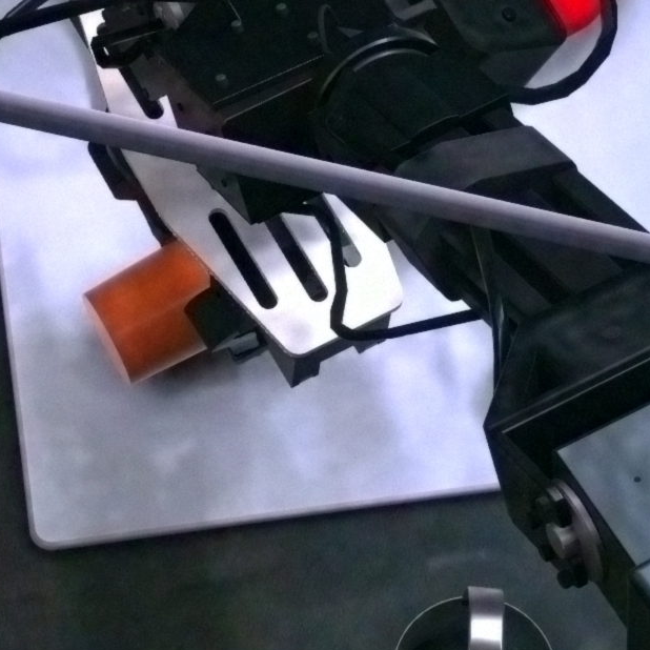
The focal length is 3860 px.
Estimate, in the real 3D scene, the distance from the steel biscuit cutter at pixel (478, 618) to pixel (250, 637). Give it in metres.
Approx. 0.10 metres
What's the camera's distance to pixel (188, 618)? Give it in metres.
Approx. 1.32 metres
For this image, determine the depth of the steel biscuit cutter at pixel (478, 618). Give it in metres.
Approx. 1.25 metres
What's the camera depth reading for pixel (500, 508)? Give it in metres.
Approx. 1.34 metres
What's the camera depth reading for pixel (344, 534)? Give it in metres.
Approx. 1.34 metres
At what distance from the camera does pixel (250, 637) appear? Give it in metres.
Approx. 1.32 metres
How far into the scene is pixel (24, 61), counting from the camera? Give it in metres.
Approx. 1.40 metres
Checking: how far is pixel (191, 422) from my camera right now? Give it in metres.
Approx. 1.35 metres
